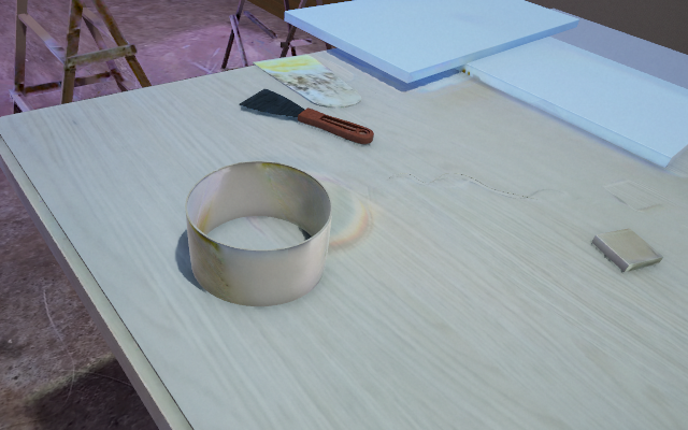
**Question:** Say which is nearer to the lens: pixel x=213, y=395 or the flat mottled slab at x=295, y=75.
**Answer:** Pixel x=213, y=395.

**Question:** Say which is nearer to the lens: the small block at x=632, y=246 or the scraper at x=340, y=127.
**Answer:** The small block.

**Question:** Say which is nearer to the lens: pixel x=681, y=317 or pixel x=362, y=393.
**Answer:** Pixel x=362, y=393.

